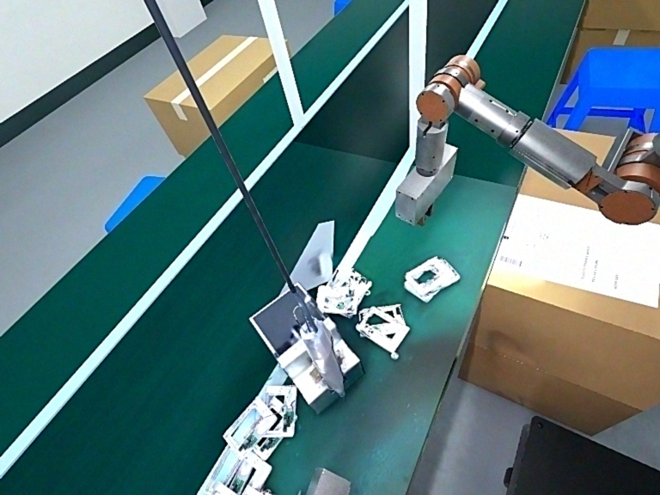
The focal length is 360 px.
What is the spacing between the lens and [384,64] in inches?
57.62

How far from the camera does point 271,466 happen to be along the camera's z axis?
665mm

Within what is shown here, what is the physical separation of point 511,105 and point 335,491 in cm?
117.7

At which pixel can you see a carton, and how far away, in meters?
(499, 369), 1.120 meters

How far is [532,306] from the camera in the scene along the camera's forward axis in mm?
804

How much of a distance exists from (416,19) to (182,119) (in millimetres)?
1204

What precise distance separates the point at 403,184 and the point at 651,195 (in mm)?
346

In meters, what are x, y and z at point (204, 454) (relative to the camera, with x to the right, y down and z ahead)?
(-0.242, 0.398, 0.702)

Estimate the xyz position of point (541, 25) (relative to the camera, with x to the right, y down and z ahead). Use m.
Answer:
(0.826, -0.866, 1.422)

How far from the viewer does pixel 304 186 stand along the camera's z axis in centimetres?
110.9

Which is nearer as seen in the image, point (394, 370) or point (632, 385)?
point (394, 370)

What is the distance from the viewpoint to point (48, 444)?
2.516 ft

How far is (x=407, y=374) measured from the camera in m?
0.721

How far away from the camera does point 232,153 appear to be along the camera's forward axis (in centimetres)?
126.9

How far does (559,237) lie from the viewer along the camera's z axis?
0.859 meters

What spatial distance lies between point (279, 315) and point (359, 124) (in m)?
0.811

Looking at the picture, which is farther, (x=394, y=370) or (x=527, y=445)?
(x=527, y=445)

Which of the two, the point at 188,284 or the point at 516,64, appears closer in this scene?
the point at 188,284
